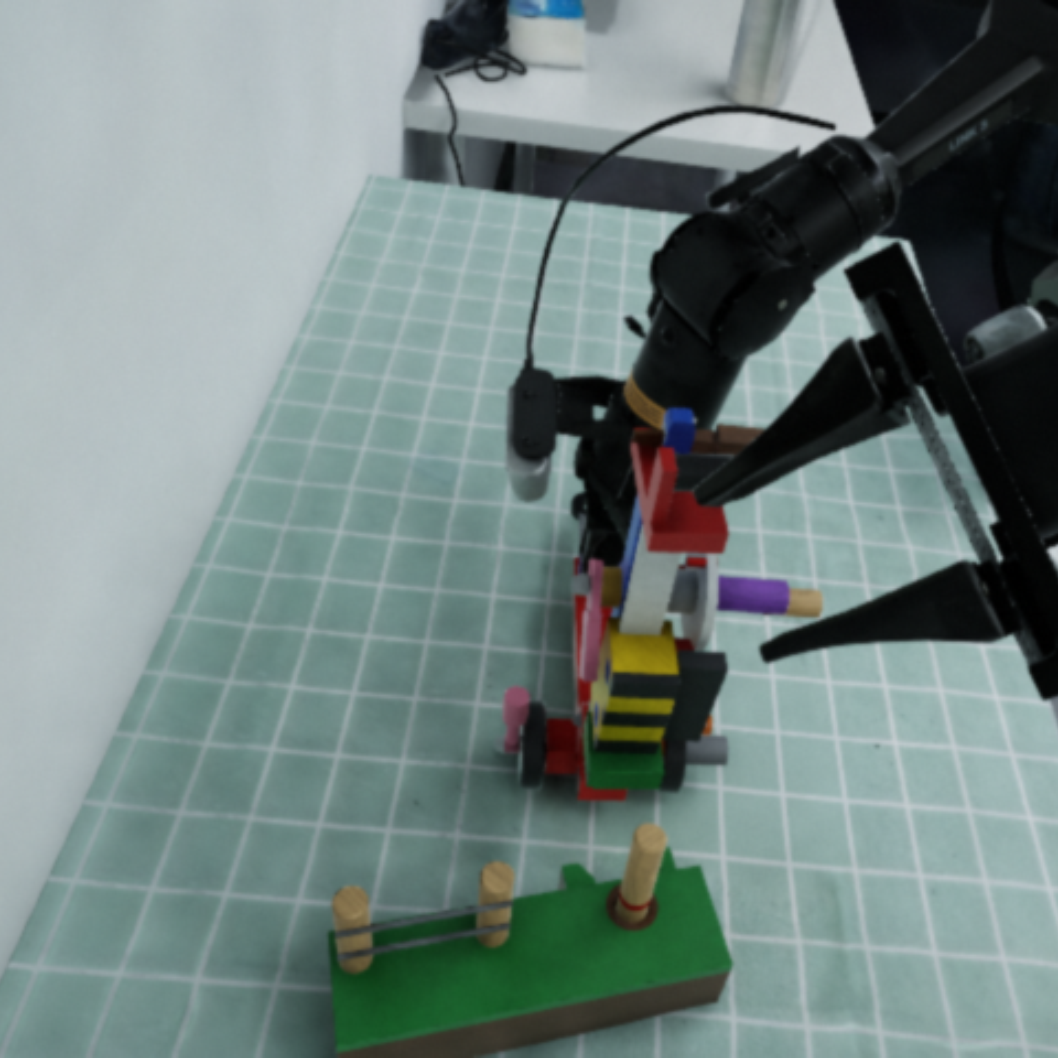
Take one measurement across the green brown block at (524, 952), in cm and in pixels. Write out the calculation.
Physical size ≈ 19.1 cm
Opposite edges: (331, 985), (718, 920)
Apparent size = √((718 - 331)² + (985 - 920)²) = 392 px
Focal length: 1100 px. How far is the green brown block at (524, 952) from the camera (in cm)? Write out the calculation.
Depth = focal length × physical size / apparent size = 1100 × 19.1 / 392 = 53.6 cm
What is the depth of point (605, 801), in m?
0.662
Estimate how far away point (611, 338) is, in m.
1.018
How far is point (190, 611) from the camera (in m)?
0.726
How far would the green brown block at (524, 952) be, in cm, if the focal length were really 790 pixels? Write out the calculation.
Depth = focal length × physical size / apparent size = 790 × 19.1 / 392 = 38.5 cm
